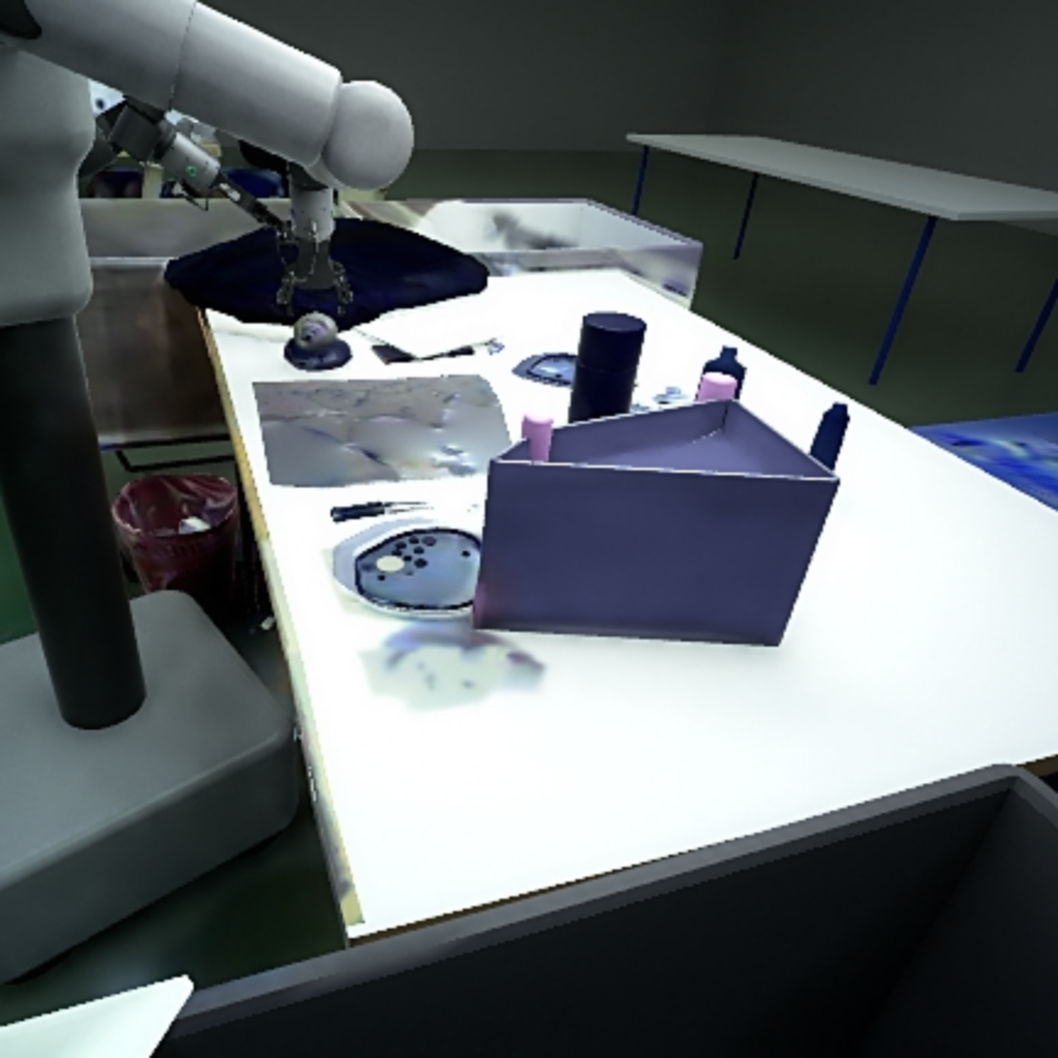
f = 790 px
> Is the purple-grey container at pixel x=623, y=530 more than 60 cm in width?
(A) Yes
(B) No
B
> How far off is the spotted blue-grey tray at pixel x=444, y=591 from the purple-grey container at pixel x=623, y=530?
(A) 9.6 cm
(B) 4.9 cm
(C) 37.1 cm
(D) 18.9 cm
D
